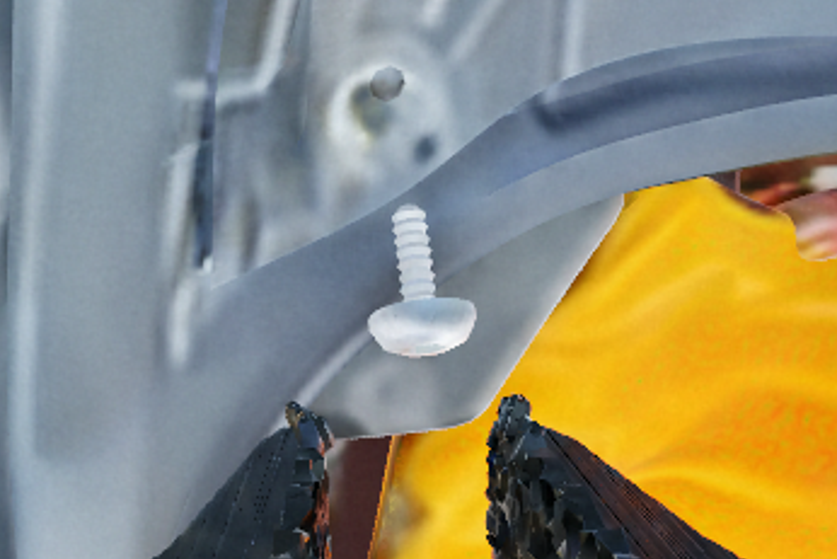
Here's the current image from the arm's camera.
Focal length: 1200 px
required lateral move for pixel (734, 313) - Right.
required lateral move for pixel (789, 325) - Right.
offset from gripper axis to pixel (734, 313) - 5.4 cm right, then 2.3 cm down.
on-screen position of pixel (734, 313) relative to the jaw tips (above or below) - Above.
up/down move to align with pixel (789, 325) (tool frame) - 2.5 cm down.
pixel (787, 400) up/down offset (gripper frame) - 3.4 cm down.
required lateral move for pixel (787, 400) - Right.
